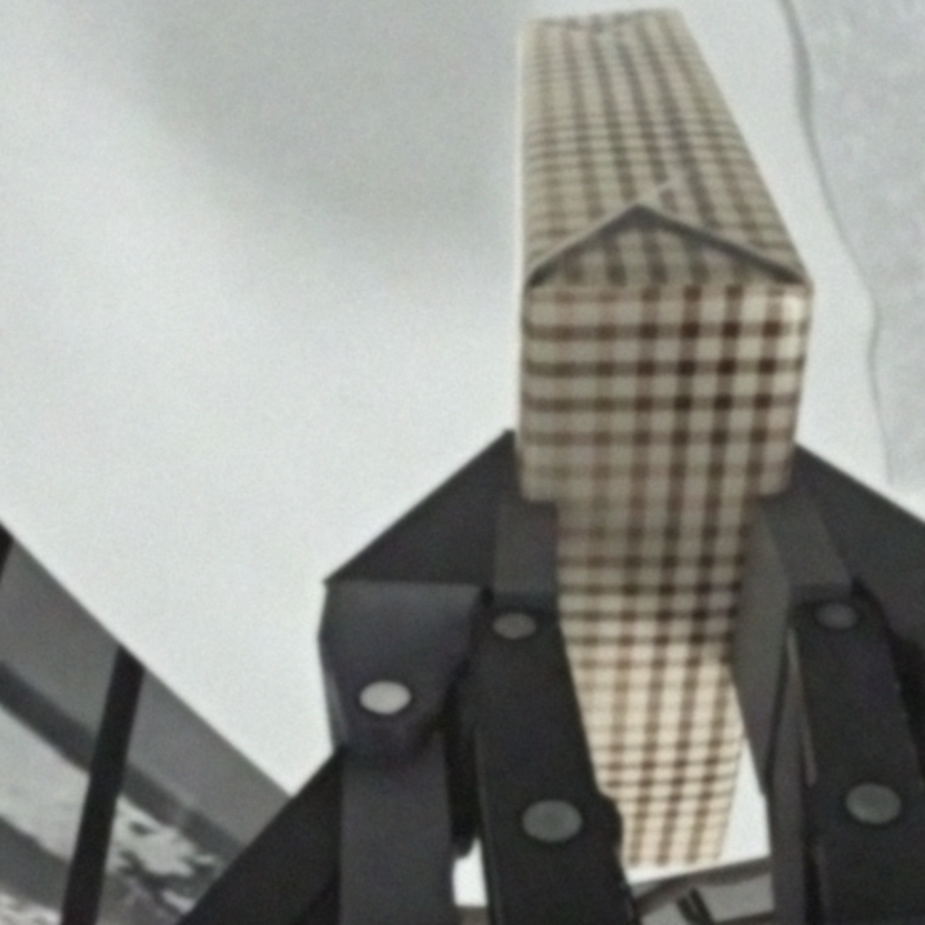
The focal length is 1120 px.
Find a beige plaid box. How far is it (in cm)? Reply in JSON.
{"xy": [606, 275], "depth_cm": 10.6}
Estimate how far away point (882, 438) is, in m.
0.336
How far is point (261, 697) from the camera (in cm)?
41.7
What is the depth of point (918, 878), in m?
0.067
